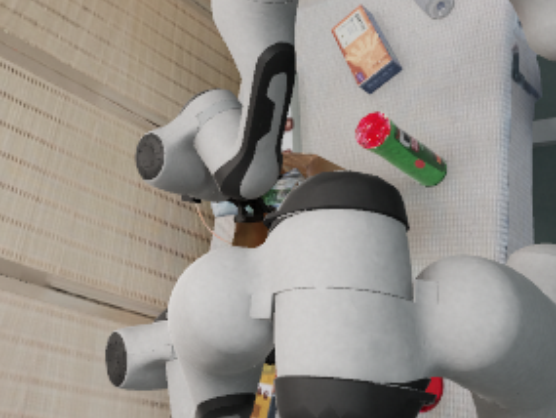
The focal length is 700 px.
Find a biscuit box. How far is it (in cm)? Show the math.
Location: (359, 55)
Opposite edges: (345, 60), (386, 37)
Size in pixels = sqrt((386 - 345)^2 + (60 - 37)^2) = 47 px
Actual size ≈ 10.1 cm
Depth = focal length * actual size / size in pixels = 700 * 10.1 / 47 = 150.4 cm
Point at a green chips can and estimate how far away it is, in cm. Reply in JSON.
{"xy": [383, 129], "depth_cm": 120.6}
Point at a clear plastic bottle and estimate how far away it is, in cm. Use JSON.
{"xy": [441, 2], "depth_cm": 144.4}
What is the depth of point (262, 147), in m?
0.939
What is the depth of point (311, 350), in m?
0.514
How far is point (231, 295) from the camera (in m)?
0.576
